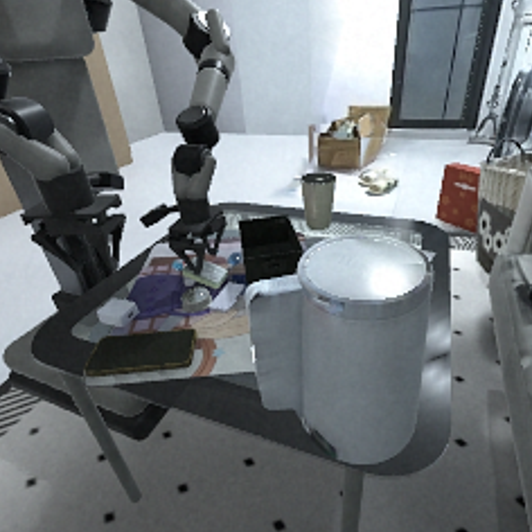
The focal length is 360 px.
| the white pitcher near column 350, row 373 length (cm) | 25.2 |
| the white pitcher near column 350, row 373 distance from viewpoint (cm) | 34.2 |
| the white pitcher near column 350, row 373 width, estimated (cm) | 17.3 |
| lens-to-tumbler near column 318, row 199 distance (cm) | 85.0 |
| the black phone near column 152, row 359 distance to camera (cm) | 54.5 |
